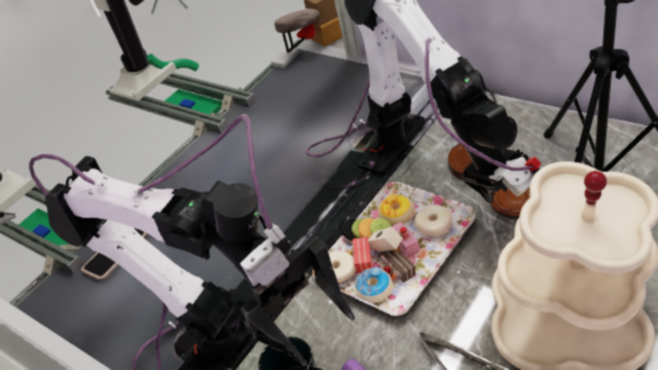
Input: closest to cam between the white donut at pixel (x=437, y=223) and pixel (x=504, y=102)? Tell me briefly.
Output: The white donut at pixel (x=437, y=223).
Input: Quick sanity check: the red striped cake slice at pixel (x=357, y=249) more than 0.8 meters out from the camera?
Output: Yes.
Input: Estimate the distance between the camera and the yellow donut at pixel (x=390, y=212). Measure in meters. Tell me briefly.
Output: 1.38 meters.
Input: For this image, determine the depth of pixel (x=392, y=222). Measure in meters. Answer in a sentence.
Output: It's roughly 1.38 meters from the lens.
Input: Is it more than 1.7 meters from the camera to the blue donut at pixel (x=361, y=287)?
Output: No.
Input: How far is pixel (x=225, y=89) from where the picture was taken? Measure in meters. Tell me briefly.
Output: Roughly 1.85 meters from the viewpoint.
